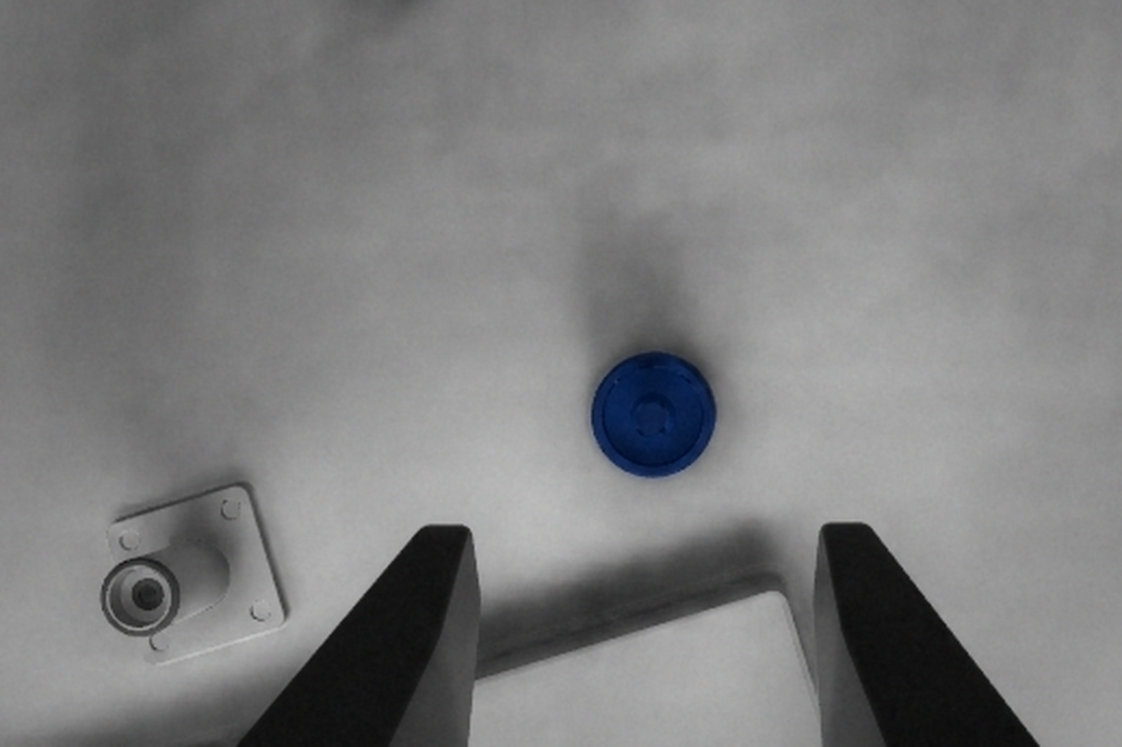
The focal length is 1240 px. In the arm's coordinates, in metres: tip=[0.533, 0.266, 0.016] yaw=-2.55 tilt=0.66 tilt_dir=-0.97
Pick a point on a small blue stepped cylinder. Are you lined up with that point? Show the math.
Small blue stepped cylinder: pixel (674, 403)
Spot straight below the gripper: (655, 516)
Error right in the image ~ 0.003 m
Error up in the image ~ 0.013 m
Image right, in the arm's axes = (cos(yaw), sin(yaw)) = (cos(-2.55), sin(-2.55)) = (-0.830, -0.558)
Image up, in the arm's axes = (-sin(yaw), cos(yaw)) = (0.558, -0.830)
Move = error right * image right + error up * image up = 0.003 * (-0.830, -0.558) + 0.013 * (0.558, -0.830) = (0.005, -0.012) m
Target = tip + move = (0.533, 0.266) + (0.005, -0.012) = (0.538, 0.254) m
Length of the move = sqrt(0.005**2 + (-0.012)**2) = 0.013 m
Lined up (within 0.02 m)? 0.013 < 0.02, so yes
